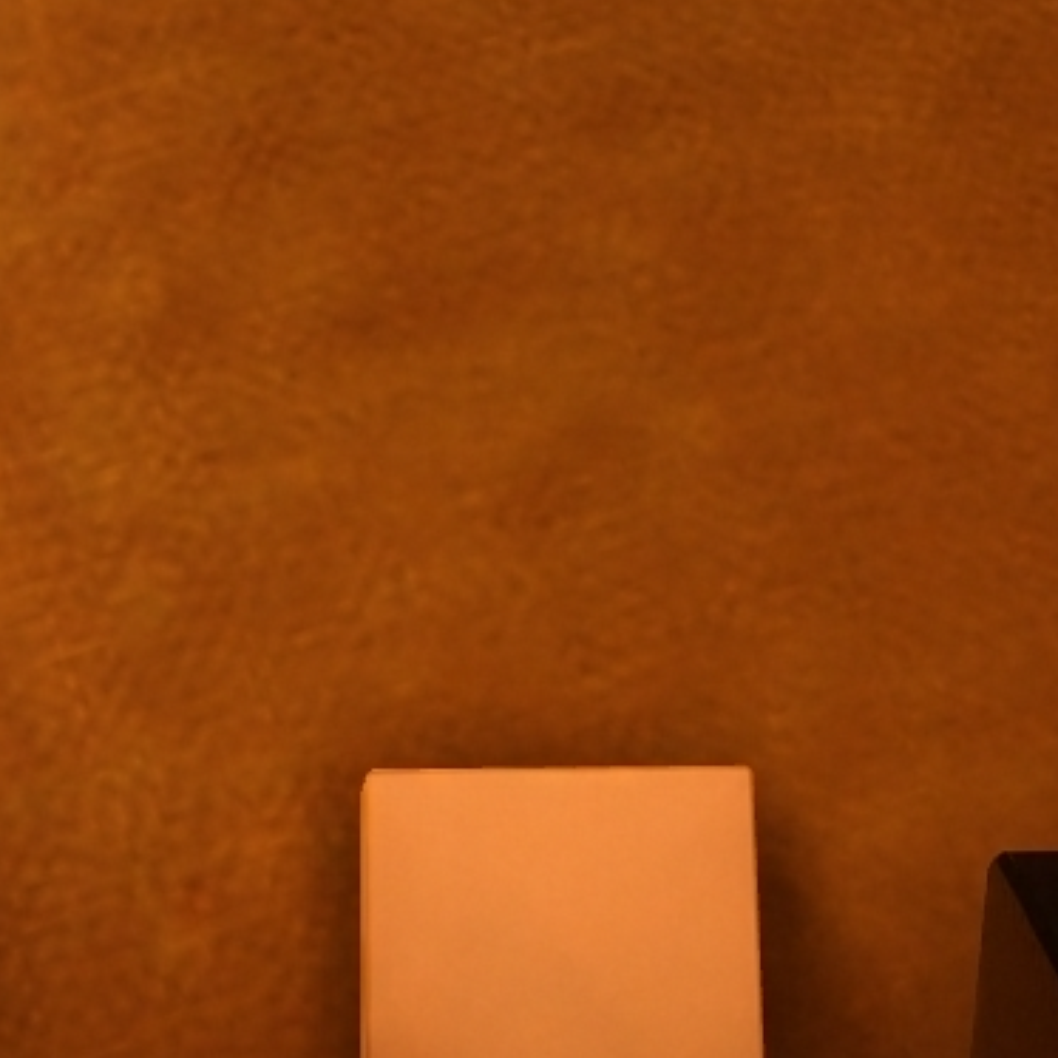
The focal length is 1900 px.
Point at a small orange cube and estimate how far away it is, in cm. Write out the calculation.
Location: (543, 988)
Opposite edges: (360, 976), (760, 970)
Size in pixels = √((760 - 360)² + (976 - 970)²) = 400 px
Actual size ≈ 2.5 cm
Depth = focal length · actual size / size in pixels = 1900 · 2.5 / 400 = 11.9 cm
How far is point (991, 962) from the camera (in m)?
0.10
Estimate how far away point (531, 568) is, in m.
0.15
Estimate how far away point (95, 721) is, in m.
0.15
